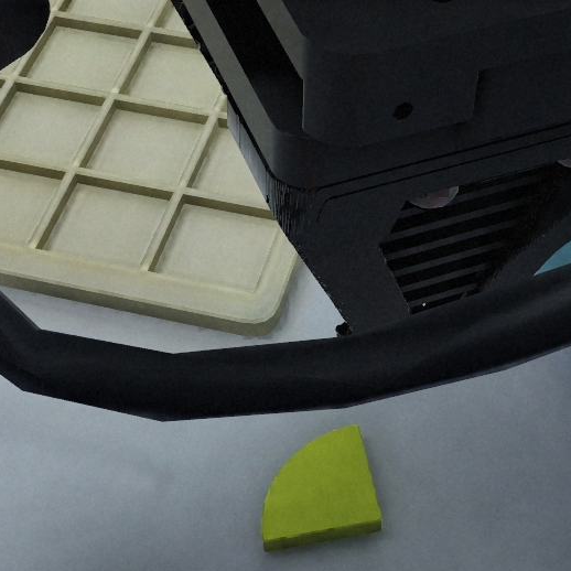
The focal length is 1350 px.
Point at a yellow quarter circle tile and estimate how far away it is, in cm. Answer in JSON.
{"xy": [342, 486], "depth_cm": 29.2}
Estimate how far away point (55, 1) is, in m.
0.397
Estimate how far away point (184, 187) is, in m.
0.349
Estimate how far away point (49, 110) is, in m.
0.373
